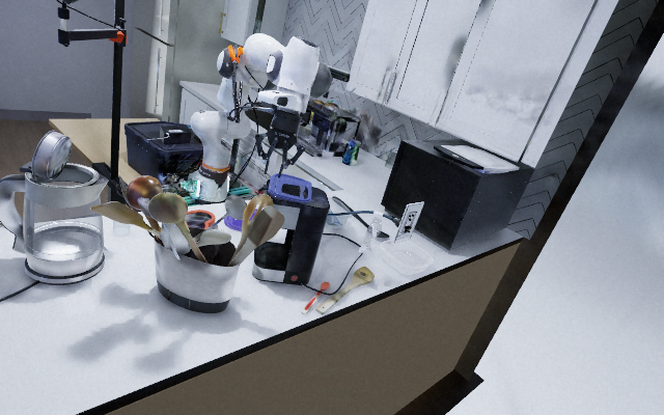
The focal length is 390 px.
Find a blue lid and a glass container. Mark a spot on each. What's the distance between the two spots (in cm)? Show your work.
Blue lid: at (272, 191), depth ~ 99.5 cm
Glass container: at (63, 224), depth ~ 83.2 cm
Gap across the image ~ 42.7 cm
Depth gap = 99.5 - 83.2 = 16.3 cm
Total distance = sqrt(gap across the image**2 + depth gap**2) = sqrt(42.7**2 + 16.3**2) = 45.7 cm
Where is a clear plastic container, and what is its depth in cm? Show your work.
Location: (391, 251)
Opposite edges: (383, 241), (425, 269)
Size in pixels = sqrt((425 - 383)**2 + (269 - 241)**2) = 50 px
Physical size ~ 17.6 cm
Distance = focal length * physical size / size in pixels = 390 * 17.6 / 50 = 137.3 cm
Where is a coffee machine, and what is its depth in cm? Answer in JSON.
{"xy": [301, 249], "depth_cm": 104.9}
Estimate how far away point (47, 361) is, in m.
0.714
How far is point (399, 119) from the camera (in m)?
2.357
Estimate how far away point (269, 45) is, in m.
1.198
